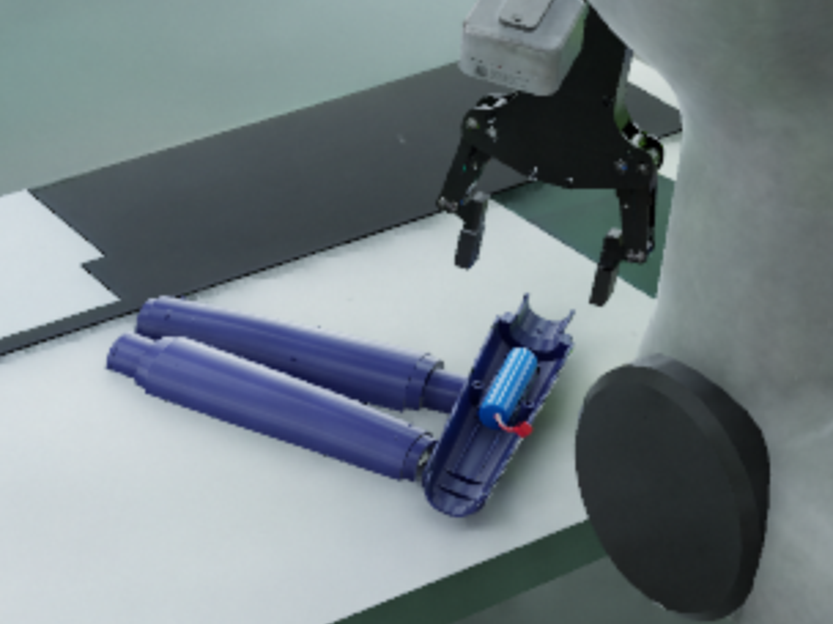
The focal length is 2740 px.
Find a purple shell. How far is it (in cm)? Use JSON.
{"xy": [223, 387], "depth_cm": 125.1}
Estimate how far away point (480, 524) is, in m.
1.184
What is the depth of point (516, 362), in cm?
126.7
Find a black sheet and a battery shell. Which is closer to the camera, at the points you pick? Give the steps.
Black sheet: at (313, 157), depth ≈ 147.7 cm
Battery shell: at (500, 376), depth ≈ 125.9 cm
Depths: 125.9 < 147.7
Closer: battery shell
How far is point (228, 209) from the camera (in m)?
1.424
